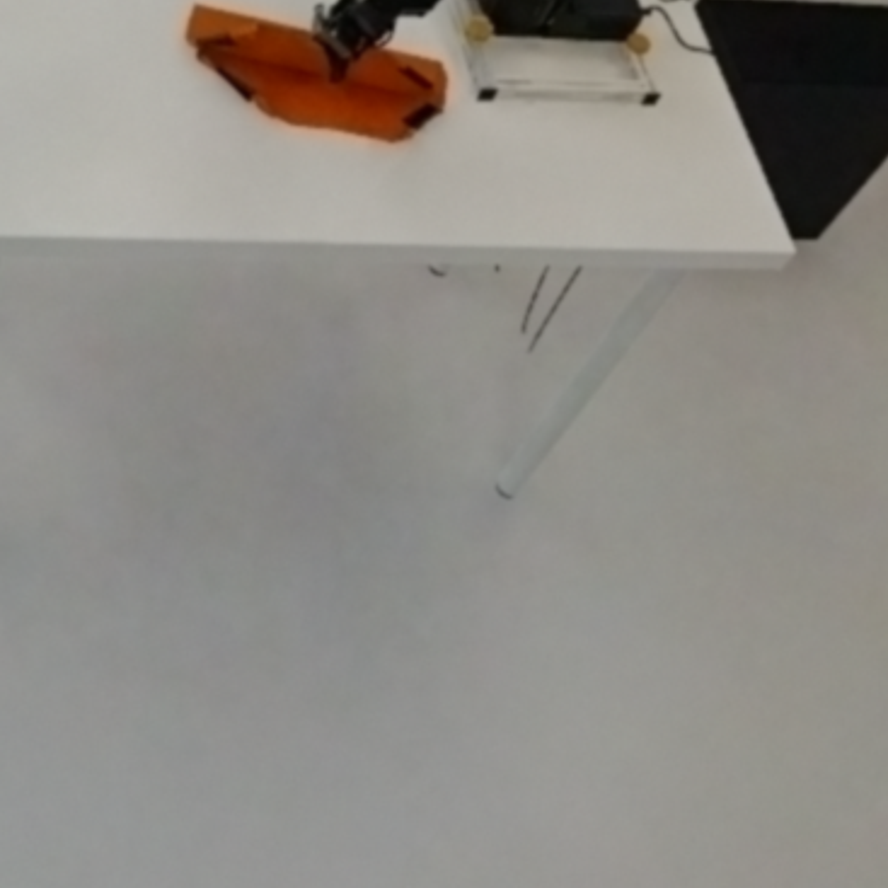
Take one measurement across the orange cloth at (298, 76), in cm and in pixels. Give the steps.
Physical span ≈ 28.5 cm
Edges: (196, 53), (442, 110)
Span in pixels = sqrt((442 - 196)^2 + (110 - 53)^2) = 253 px
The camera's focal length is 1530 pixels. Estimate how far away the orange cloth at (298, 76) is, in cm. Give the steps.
Distance from the camera = focal length * physical span / span in pixels = 1530 * 28.5 / 253 = 172.4 cm
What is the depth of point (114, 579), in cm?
215.3
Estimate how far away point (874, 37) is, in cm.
258.5
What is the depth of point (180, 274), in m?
2.456
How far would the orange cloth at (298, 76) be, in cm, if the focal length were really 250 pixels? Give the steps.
Distance from the camera = focal length * physical span / span in pixels = 250 * 28.5 / 253 = 28.2 cm
